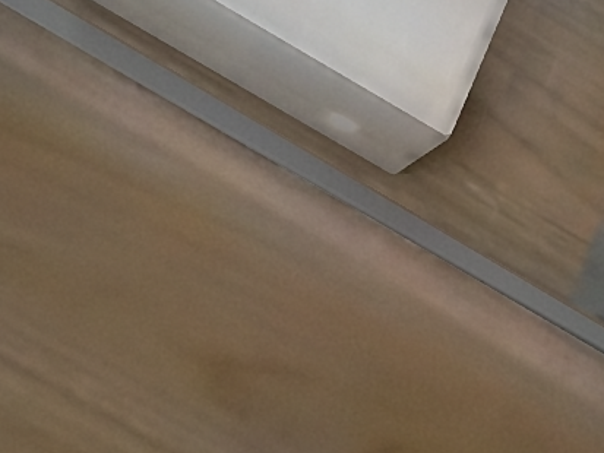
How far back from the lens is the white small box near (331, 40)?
1170 mm
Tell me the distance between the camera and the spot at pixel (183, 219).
1131 mm
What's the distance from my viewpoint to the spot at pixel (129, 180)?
1127 mm
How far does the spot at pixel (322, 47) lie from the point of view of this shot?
1168 mm
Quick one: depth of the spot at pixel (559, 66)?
1264 mm
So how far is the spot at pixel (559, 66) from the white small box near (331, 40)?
130 mm
